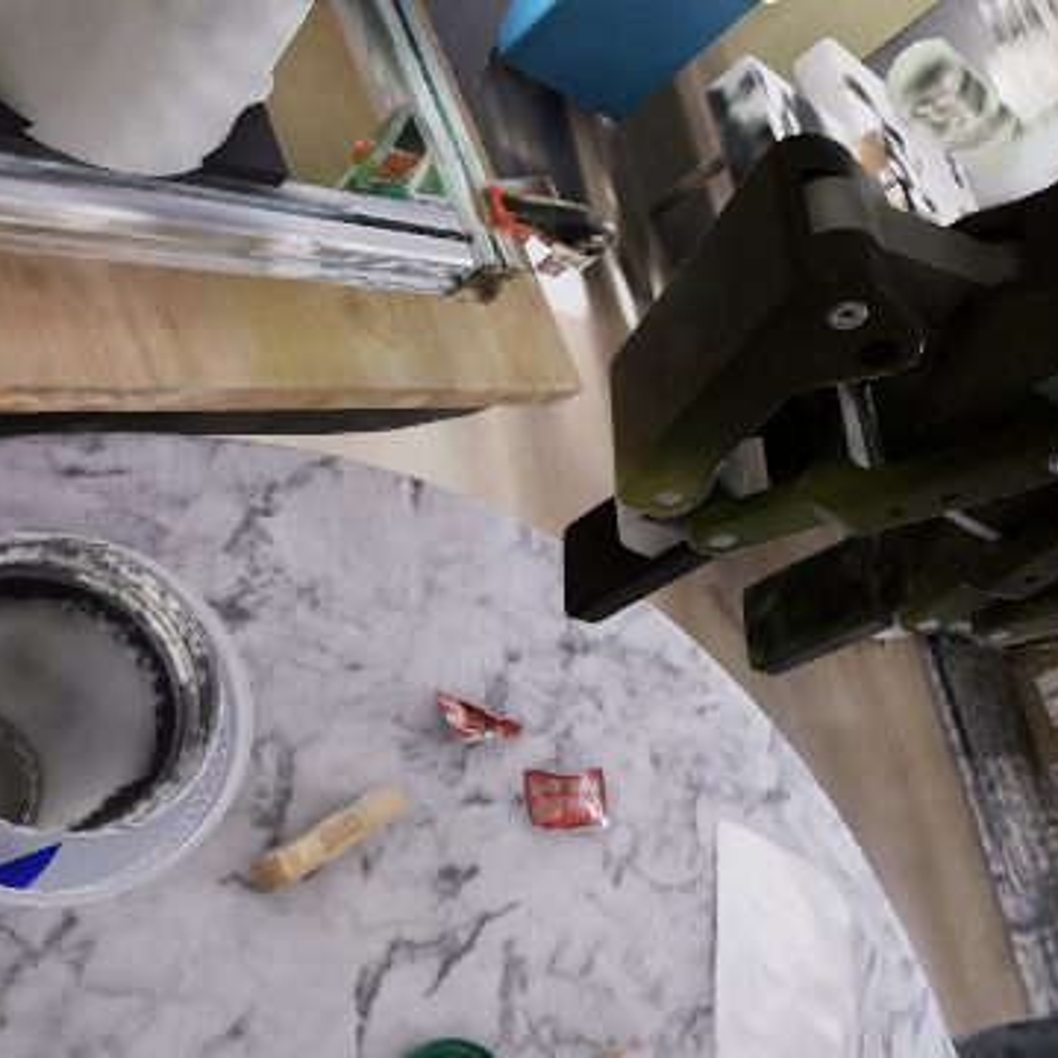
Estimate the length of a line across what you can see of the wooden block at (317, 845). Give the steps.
Physical size ≈ 7.8 cm
Edge pixels: (255, 883), (402, 794)
Size in the image = √((402 - 255)² + (883 - 794)²) = 172 px
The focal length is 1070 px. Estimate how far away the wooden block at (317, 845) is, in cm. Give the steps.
Distance from the camera = focal length × physical size / size in the image = 1070 × 7.8 / 172 = 48.5 cm
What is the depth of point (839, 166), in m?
0.139
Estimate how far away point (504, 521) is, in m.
0.709
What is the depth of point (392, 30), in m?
0.683
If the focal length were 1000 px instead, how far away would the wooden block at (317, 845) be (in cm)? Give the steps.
Distance from the camera = focal length × physical size / size in the image = 1000 × 7.8 / 172 = 45.3 cm
